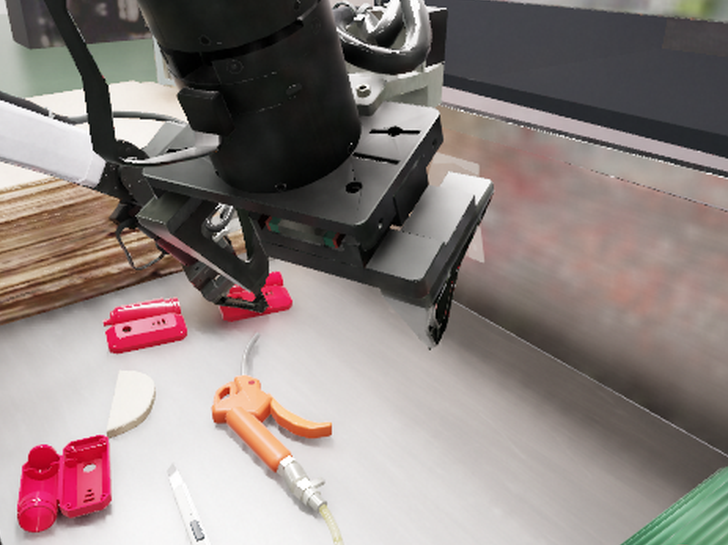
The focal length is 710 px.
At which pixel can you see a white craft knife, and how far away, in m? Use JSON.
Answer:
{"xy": [195, 530], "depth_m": 0.574}

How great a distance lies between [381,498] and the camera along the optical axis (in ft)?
2.037

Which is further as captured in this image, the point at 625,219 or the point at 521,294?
the point at 521,294

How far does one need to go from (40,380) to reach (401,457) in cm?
41.3

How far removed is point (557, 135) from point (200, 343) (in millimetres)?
472

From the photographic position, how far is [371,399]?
2.457 feet

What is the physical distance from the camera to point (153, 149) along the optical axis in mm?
812

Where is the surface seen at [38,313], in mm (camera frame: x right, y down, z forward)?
(-421, 53, 911)

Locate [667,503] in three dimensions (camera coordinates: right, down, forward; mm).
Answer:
(262, 200, 616)

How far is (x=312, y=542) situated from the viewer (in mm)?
577

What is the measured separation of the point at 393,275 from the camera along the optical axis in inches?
9.25

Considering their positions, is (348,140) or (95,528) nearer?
(348,140)

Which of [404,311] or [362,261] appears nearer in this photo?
[362,261]

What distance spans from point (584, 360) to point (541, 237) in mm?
143

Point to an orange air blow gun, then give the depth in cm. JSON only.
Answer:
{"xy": [241, 412], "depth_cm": 69.2}

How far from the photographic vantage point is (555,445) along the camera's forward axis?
0.684 meters

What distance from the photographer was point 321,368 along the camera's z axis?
80.1 cm

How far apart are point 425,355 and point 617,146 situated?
0.313m

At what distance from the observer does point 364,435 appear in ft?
2.285
